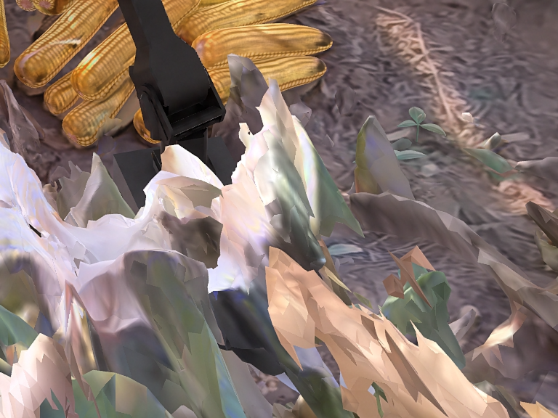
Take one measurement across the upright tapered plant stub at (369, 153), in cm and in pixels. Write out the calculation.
Real span ≈ 3.6 cm
Edges: (356, 153), (384, 155)
Span in pixels = √((384 − 356)² + (155 − 153)²) = 28 px
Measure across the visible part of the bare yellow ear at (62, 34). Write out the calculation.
Real span ≈ 5.0 cm
Edges: (52, 24), (79, 51)
Span in pixels = √((79 − 52)² + (51 − 24)²) = 38 px
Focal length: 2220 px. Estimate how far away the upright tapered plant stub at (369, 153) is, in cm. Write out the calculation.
Depth = focal length × real span ÷ span in pixels = 2220 × 3.6 ÷ 28 = 285.4 cm
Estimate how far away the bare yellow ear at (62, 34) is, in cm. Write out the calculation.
Depth = focal length × real span ÷ span in pixels = 2220 × 5.0 ÷ 38 = 292.1 cm
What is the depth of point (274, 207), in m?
2.16
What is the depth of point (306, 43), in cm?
298.6
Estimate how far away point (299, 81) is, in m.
2.96
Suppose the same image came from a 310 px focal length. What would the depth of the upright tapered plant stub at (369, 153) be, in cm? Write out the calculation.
Depth = focal length × real span ÷ span in pixels = 310 × 3.6 ÷ 28 = 39.9 cm
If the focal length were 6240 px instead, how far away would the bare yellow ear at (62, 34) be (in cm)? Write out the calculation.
Depth = focal length × real span ÷ span in pixels = 6240 × 5.0 ÷ 38 = 821.1 cm
